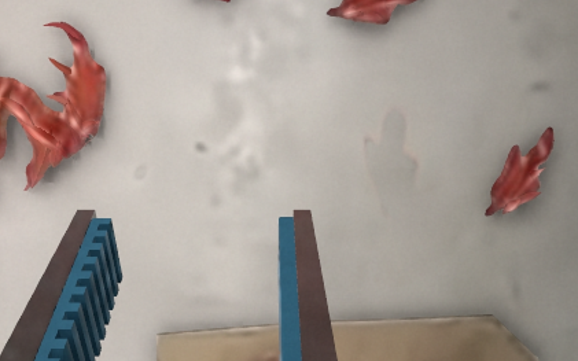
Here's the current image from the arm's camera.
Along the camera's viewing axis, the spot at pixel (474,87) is 22.1 cm out.
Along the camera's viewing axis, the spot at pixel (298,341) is 9.2 cm out.
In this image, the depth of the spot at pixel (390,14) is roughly 21.6 cm.
